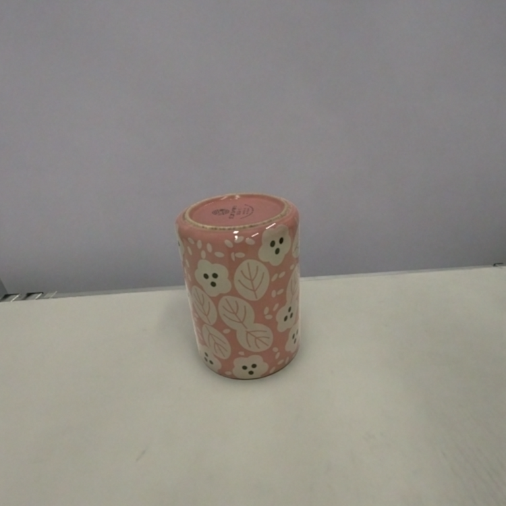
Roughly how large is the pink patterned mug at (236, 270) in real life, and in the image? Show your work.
True span ≈ 14.1 cm
Edges: (236, 193), (238, 380)
Apparent span = √((238 - 236)² + (380 - 193)²) = 187 px
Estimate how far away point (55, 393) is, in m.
0.22
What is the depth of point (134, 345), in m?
0.26
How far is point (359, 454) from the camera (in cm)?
16.7
